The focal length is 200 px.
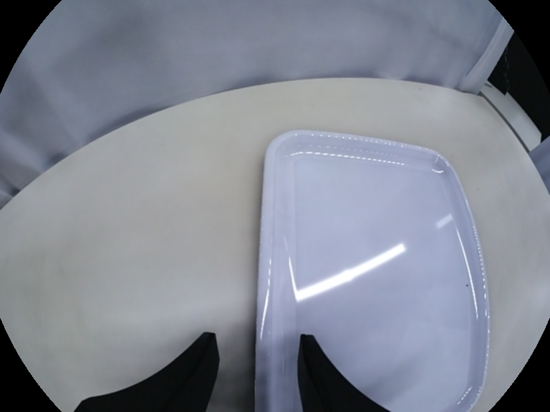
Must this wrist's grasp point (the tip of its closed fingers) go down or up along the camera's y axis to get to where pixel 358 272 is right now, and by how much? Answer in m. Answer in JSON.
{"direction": "up", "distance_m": 0.025}

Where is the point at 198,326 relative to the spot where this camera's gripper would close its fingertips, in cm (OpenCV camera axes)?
(-3.8, 0.5, 2.2)

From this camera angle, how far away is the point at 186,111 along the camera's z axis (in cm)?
19.1

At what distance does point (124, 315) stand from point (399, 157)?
0.846 ft

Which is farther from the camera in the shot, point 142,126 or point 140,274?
point 142,126

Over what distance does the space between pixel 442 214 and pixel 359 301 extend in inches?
4.47

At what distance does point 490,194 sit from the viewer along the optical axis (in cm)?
15.8

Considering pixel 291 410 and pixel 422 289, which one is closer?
pixel 291 410

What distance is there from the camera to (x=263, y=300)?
0.330 feet

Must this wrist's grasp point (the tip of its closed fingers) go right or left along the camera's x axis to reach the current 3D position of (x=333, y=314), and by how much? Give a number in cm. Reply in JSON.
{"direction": "right", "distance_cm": 4.3}

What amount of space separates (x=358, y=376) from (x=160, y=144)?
0.243 metres

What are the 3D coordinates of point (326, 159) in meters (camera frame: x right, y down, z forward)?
(0.042, -0.038, 0.160)

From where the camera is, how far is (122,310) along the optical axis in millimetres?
102

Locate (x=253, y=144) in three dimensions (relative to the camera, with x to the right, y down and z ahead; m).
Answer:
(-0.018, -0.053, 0.168)

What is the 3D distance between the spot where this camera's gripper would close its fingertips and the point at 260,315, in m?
0.019

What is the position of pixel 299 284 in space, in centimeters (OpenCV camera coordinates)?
(1.5, 4.7, 11.6)

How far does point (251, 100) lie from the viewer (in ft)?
0.652

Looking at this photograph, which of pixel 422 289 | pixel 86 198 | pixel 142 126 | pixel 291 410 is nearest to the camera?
pixel 291 410

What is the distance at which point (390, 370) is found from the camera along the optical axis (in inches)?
3.44

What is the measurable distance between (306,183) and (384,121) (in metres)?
0.136

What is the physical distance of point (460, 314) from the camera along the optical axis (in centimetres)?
10.0

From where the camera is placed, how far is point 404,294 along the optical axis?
0.112 metres

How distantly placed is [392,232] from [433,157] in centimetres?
10.5

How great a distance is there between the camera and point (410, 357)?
0.090 meters

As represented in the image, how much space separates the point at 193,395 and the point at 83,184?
22.0 cm

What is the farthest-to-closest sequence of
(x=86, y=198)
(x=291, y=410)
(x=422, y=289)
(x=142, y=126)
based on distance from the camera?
(x=142, y=126) > (x=86, y=198) > (x=422, y=289) > (x=291, y=410)

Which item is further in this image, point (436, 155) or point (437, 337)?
point (436, 155)
